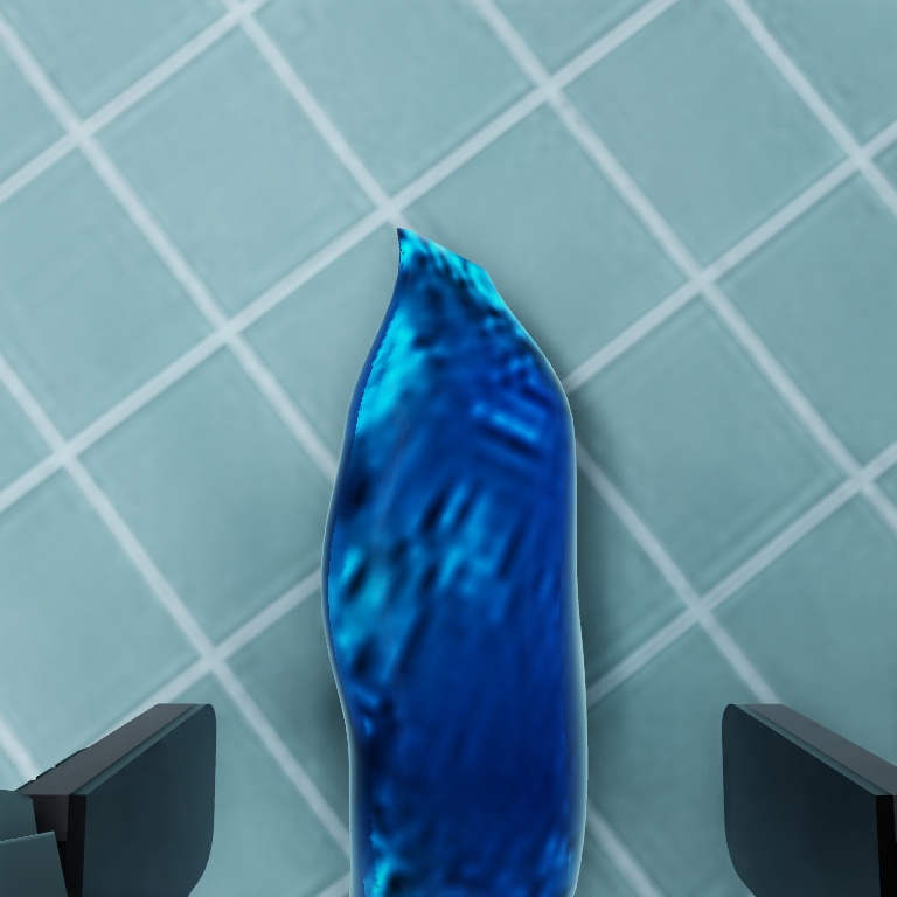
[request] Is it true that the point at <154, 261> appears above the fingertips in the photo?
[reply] yes
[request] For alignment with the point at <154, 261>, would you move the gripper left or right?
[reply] left
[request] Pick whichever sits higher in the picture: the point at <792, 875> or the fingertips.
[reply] the fingertips
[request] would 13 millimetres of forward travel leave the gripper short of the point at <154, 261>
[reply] yes
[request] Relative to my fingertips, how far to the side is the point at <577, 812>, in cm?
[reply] 1.6 centimetres right
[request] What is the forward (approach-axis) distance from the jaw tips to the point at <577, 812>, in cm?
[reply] 0.6 centimetres
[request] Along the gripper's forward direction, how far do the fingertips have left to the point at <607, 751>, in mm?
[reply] 34 millimetres
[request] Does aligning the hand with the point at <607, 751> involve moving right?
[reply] yes
